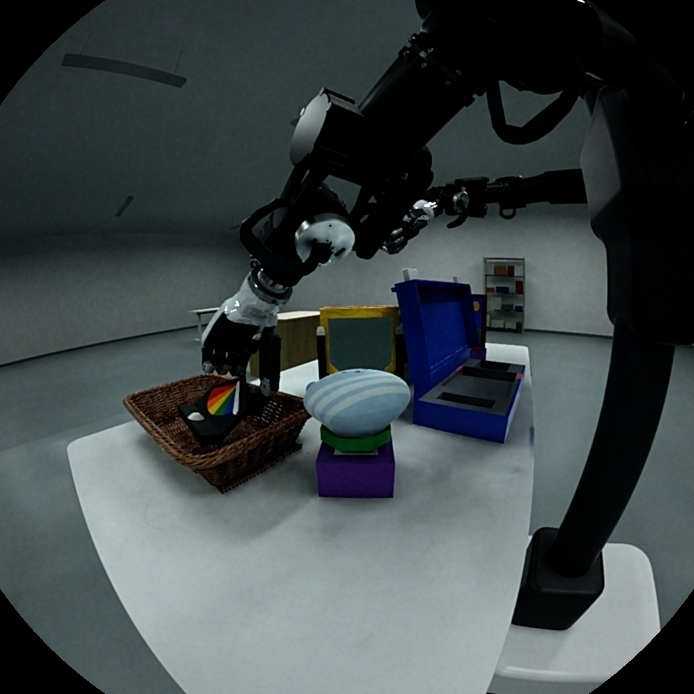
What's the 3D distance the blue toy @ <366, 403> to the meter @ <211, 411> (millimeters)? ~208 mm
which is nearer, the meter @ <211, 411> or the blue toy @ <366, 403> the blue toy
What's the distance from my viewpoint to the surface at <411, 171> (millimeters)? ~182 mm
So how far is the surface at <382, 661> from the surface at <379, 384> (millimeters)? ~222 mm
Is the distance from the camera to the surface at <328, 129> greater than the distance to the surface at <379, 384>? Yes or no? no
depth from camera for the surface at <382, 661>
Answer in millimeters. ~100 mm
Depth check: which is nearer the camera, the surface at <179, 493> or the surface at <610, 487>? the surface at <179, 493>
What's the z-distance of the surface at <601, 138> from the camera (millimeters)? ~227 mm
